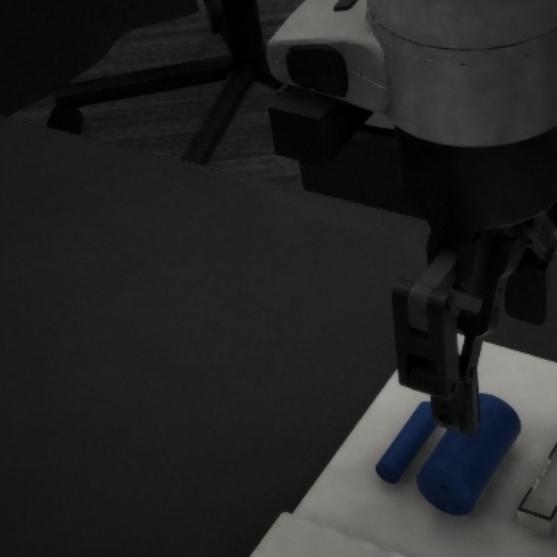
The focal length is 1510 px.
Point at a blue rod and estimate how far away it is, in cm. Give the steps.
Pixel: (399, 456)
Edges: (397, 434), (420, 450)
Size in the image = √((420 - 397)² + (450 - 434)²) = 28 px
Physical size ≈ 1.5 cm
Depth = focal length × physical size / size in the image = 1510 × 1.5 / 28 = 80.9 cm
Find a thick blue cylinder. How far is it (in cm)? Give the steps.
Pixel: (467, 459)
Edges: (435, 506), (505, 401)
Size in the image = √((505 - 435)² + (506 - 401)²) = 126 px
Physical size ≈ 6.6 cm
Depth = focal length × physical size / size in the image = 1510 × 6.6 / 126 = 79.1 cm
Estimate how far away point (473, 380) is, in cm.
68.3
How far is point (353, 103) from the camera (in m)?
0.622
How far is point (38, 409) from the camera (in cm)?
87.1
